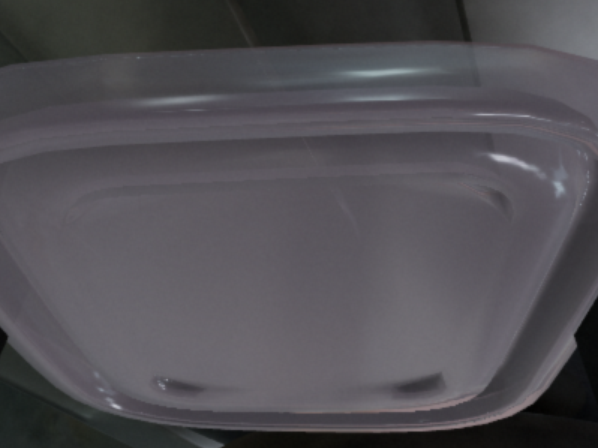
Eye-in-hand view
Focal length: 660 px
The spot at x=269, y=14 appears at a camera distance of 0.106 m.
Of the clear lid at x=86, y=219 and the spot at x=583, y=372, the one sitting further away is the spot at x=583, y=372.
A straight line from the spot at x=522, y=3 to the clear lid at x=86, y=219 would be 0.068 m long.
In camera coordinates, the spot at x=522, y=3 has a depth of 0.096 m.
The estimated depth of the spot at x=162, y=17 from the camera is 0.108 m.
